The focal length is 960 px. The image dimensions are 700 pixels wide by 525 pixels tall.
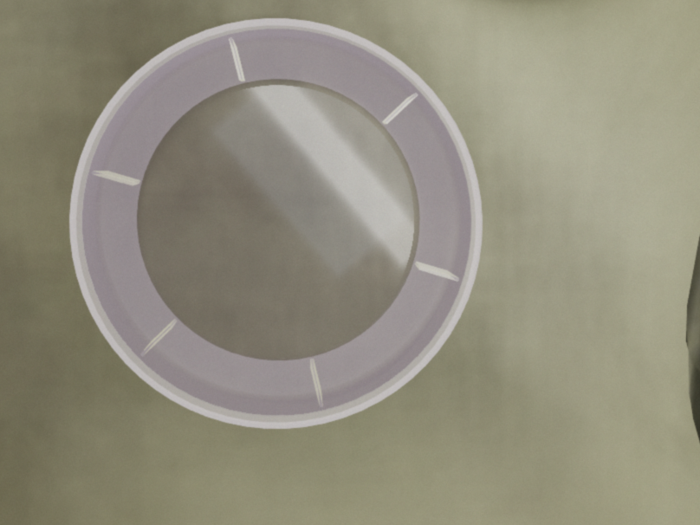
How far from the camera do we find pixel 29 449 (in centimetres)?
18.6

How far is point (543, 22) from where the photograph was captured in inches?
7.00

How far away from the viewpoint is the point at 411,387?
0.187m

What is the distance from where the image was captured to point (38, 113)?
17.7 centimetres

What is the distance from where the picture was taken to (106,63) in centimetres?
17.6

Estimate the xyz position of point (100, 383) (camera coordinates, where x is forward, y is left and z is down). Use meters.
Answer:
(0.184, 0.048, 0.023)

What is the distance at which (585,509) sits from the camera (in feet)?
0.629

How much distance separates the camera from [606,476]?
0.191 meters

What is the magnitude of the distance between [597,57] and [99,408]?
0.380 ft

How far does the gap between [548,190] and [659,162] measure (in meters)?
0.021

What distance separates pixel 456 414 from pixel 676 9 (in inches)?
3.41

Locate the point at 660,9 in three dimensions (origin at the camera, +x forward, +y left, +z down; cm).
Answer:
(17.8, -5.7, -4.7)

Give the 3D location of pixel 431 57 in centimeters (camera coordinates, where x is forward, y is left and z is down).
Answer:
(17.8, -1.5, -3.8)

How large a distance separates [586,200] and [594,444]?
0.048m

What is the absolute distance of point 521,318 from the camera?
18.6 cm

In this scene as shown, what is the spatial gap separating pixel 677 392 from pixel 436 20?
85 mm

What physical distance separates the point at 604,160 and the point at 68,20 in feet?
0.339

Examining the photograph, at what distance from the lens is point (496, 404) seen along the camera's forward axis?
188mm
